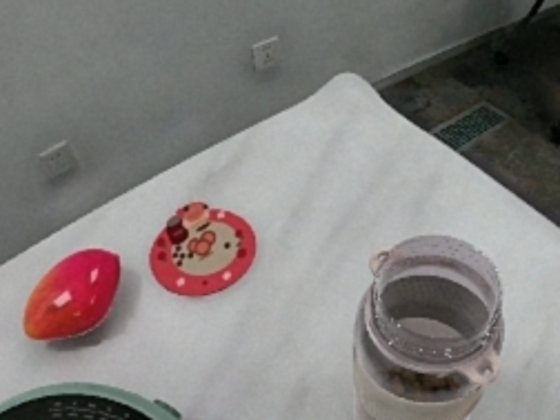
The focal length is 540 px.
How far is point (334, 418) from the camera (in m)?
0.42
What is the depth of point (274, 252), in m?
0.53
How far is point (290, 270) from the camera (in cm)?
51.1
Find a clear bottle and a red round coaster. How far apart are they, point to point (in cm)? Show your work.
Clear bottle: at (410, 341), depth ≈ 24.2 cm
Red round coaster: at (198, 265), depth ≈ 51.1 cm
Gap across the image ≈ 17.4 cm
Depth gap = 51.1 - 24.2 = 26.9 cm
Distance = √(gap across the image² + depth gap²) = √(17.4² + 26.9²) = 32.0 cm
